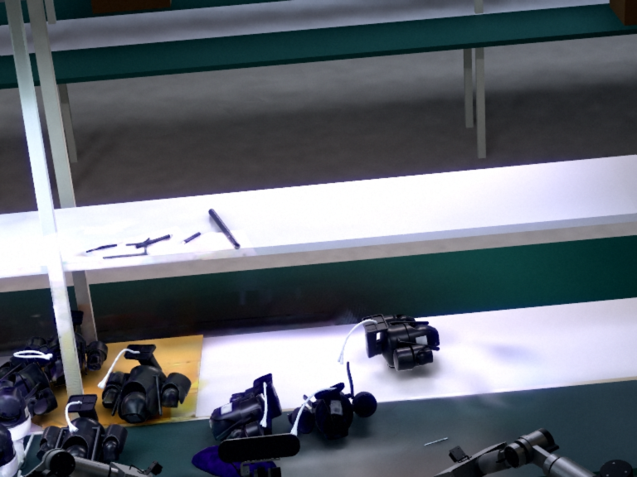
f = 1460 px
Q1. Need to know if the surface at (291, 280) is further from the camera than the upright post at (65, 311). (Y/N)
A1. Y

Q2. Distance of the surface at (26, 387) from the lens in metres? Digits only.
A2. 3.96

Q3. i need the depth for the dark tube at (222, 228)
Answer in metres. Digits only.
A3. 3.82

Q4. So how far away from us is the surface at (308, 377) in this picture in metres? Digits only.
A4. 4.06

